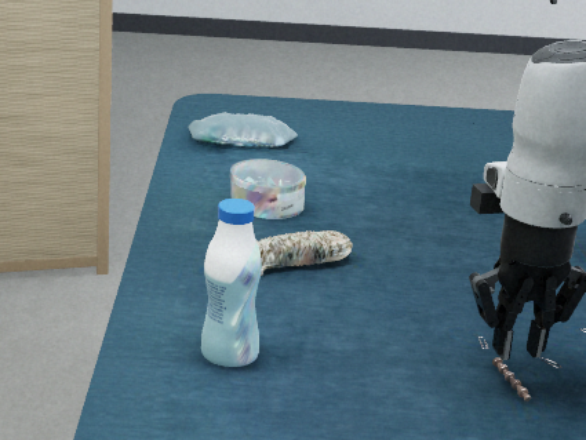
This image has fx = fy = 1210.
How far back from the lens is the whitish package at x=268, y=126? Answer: 1.97m
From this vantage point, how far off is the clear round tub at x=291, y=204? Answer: 1.71m
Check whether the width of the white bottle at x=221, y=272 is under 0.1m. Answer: yes
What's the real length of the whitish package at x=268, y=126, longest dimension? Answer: 0.18m
